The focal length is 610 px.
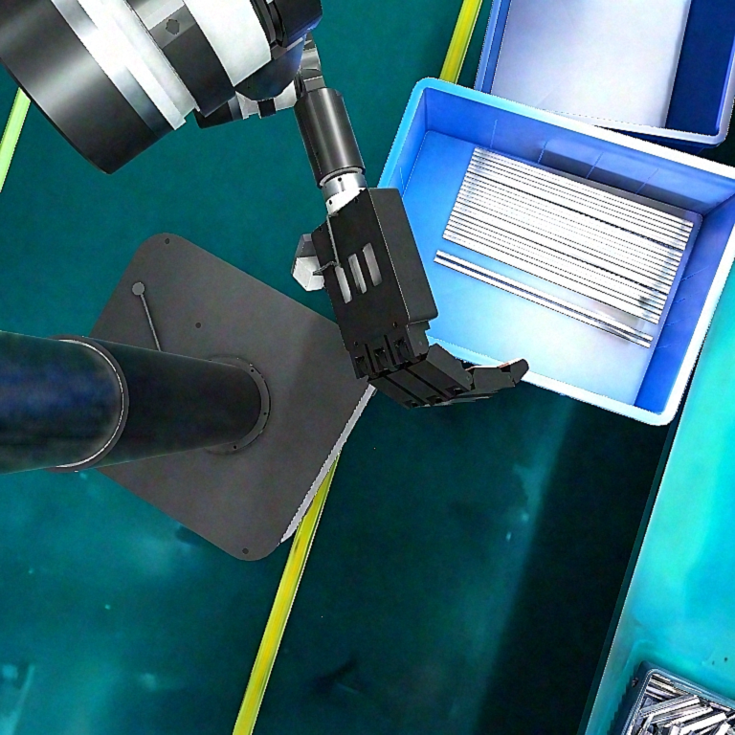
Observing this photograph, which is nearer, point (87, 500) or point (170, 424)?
point (170, 424)

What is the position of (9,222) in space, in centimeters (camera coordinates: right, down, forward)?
(-106.8, -43.2, 183.2)

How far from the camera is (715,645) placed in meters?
0.89

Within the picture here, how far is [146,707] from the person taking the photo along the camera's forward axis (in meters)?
1.70

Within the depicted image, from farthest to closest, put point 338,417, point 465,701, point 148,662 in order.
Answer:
point 148,662 → point 465,701 → point 338,417

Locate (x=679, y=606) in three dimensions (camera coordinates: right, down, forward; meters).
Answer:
(0.453, 0.347, 0.894)

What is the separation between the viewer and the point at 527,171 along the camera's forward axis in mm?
1099

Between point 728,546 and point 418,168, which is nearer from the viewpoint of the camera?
point 728,546

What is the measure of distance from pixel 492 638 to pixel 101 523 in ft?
3.67

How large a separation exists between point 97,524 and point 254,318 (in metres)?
0.88

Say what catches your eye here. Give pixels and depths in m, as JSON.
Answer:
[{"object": "long silver rod", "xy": [648, 275], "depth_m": 1.064}, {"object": "dark blue tray", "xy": [622, 728], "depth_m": 0.865}, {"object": "blue crate", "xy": [577, 367], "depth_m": 1.072}, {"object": "silver rail", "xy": [442, 254], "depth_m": 1.107}]

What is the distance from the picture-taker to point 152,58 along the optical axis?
12.27 inches

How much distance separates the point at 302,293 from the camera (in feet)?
5.62

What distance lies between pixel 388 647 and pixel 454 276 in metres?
1.05

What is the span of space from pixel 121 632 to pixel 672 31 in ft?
6.59

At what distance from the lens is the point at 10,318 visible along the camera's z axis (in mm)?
1813

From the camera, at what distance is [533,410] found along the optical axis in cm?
162.2

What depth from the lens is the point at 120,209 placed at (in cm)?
179.4
